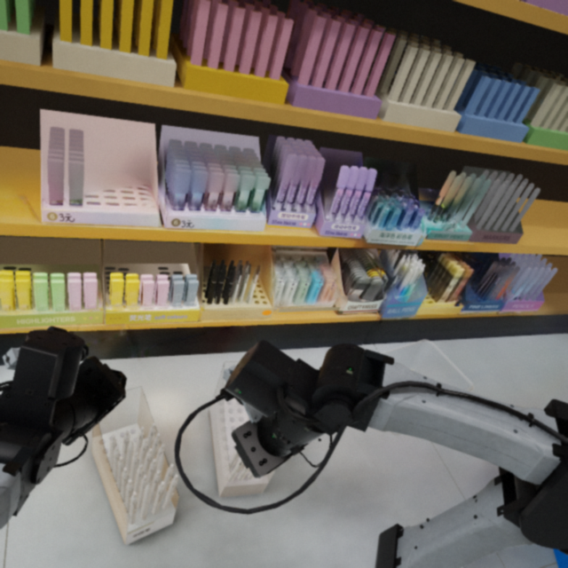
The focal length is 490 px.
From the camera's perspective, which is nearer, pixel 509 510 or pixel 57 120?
pixel 509 510

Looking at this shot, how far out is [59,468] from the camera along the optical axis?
78.9 cm

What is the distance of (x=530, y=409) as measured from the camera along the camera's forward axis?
50.1cm

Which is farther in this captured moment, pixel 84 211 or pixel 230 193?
pixel 230 193

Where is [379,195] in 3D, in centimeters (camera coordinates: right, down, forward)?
(19.2, -17.8, 97.8)

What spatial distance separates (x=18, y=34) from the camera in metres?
0.620

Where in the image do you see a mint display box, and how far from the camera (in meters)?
[440, 226], 1.046 meters

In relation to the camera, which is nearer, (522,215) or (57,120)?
(57,120)

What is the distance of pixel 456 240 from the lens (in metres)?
1.068

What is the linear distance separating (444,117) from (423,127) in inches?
1.62

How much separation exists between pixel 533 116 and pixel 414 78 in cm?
35.5

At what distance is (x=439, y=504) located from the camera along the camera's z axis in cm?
92.3

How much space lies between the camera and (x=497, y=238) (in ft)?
3.625

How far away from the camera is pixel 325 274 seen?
1.084 m

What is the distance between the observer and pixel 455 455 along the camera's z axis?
40.31 inches

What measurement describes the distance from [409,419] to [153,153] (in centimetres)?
62.0

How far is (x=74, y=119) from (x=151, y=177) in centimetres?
15.3

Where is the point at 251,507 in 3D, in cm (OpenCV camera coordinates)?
(-5.5, 37.8, 82.3)

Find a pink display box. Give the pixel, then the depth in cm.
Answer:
(98, 177), 84.2 cm
